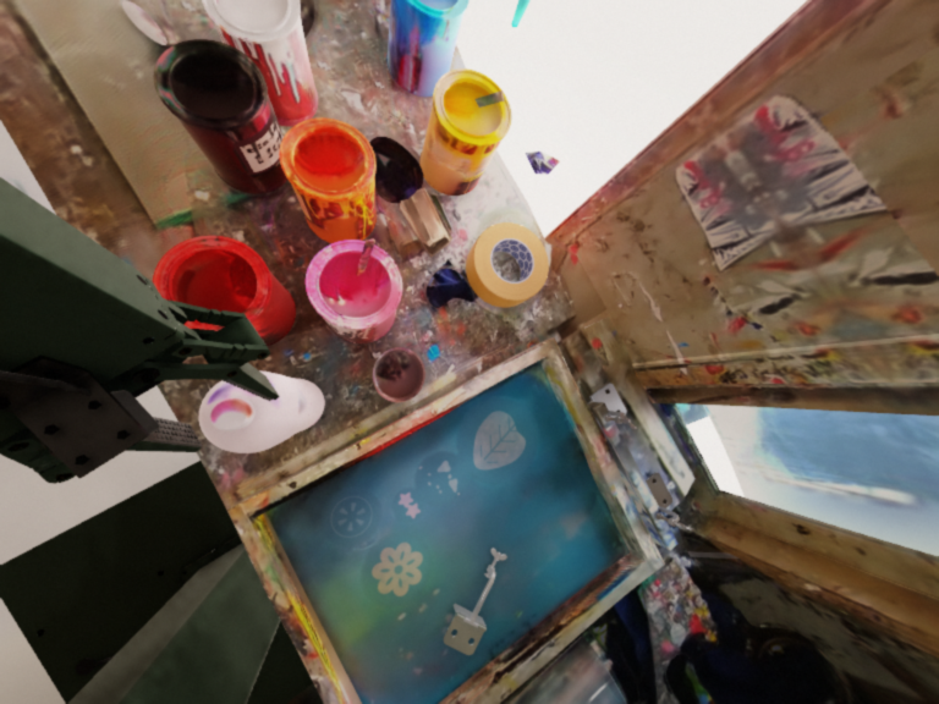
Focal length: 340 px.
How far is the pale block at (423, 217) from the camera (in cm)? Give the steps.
Real size ≈ 10.0 cm
Edge pixels: (411, 196), (442, 248)
Size in the image = √((442 − 411)² + (248 − 196)²) = 61 px
Depth = focal length × real size ÷ size in the image = 340 × 10.0 ÷ 61 = 55.7 cm
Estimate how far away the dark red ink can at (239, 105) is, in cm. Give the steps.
Real size ≈ 11.4 cm
Edge pixels: (194, 140), (266, 85)
Size in the image = √((266 − 194)² + (140 − 85)²) = 91 px
Depth = focal length × real size ÷ size in the image = 340 × 11.4 ÷ 91 = 42.6 cm
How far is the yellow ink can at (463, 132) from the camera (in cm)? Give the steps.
Real size ≈ 11.4 cm
Edge pixels: (428, 125), (501, 140)
Size in the image = √((501 − 428)² + (140 − 125)²) = 75 px
Depth = focal length × real size ÷ size in the image = 340 × 11.4 ÷ 75 = 51.7 cm
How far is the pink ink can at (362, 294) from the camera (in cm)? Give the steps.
Real size ≈ 14.0 cm
Edge pixels: (319, 251), (392, 324)
Size in the image = √((392 − 319)² + (324 − 251)²) = 103 px
Depth = focal length × real size ÷ size in the image = 340 × 14.0 ÷ 103 = 46.2 cm
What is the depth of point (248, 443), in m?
0.301
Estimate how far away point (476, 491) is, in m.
0.565
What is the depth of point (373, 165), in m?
0.443
